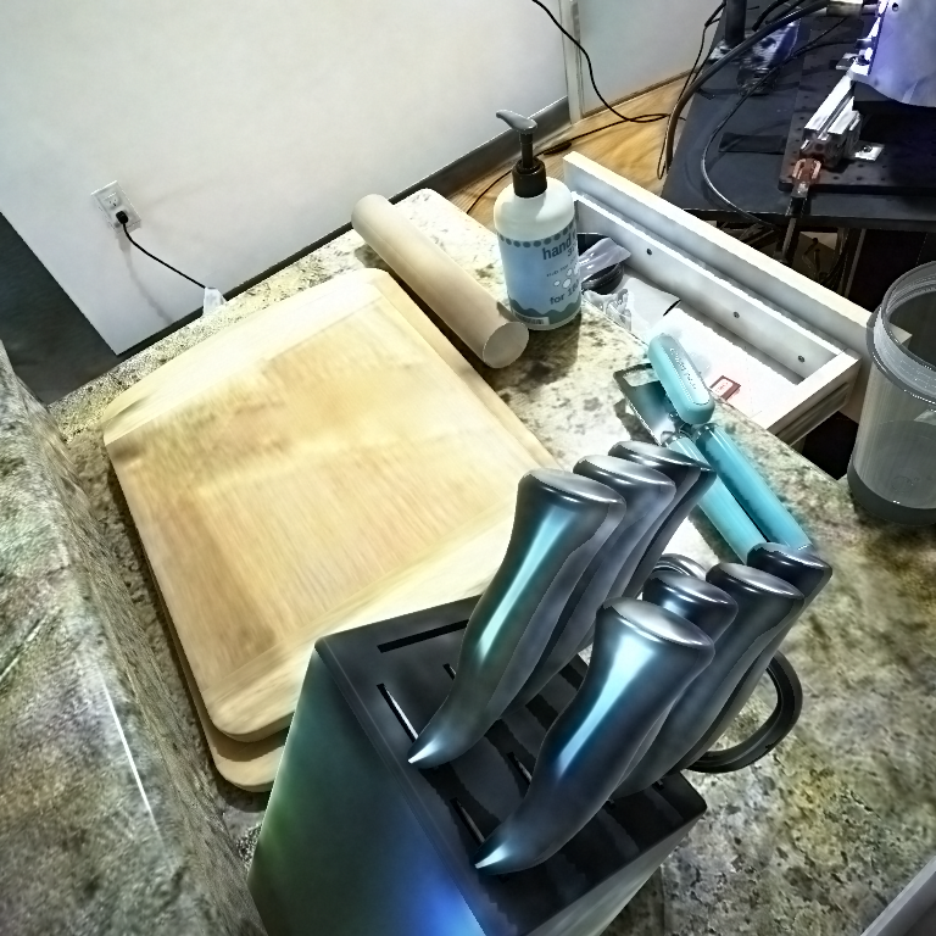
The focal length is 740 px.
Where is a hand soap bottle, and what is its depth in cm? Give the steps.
Position in the image: (533, 251)
Edges: (501, 261), (577, 248)
Span in the image = √((577 − 501)² + (261 − 248)²) = 77 px
Real span ≈ 6.6 cm
Distance = focal length × real span / span in the image = 740 × 6.6 / 77 = 63.4 cm
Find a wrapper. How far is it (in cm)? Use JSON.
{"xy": [605, 249], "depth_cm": 87.9}
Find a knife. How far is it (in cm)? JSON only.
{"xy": [564, 514], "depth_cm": 18.9}
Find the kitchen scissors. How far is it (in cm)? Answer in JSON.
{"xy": [765, 744], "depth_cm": 29.3}
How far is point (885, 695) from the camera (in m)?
0.448
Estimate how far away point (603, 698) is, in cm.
18.7
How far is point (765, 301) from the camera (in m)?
0.755
